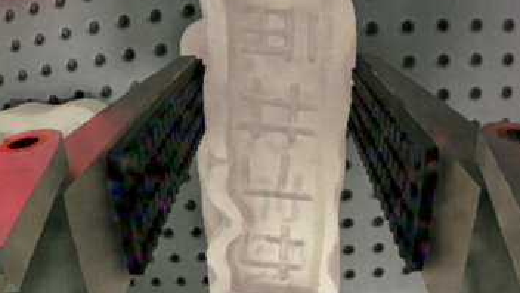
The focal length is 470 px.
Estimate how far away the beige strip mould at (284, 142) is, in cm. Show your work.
Real size ≈ 3.7 cm
Opposite edges: (207, 142), (345, 142)
Apparent size = 345 − 207 = 138 px
Distance = focal length × real size / apparent size = 470 × 3.7 / 138 = 12.6 cm
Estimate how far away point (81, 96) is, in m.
0.177
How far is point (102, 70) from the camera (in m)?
0.170
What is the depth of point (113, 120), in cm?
7.0
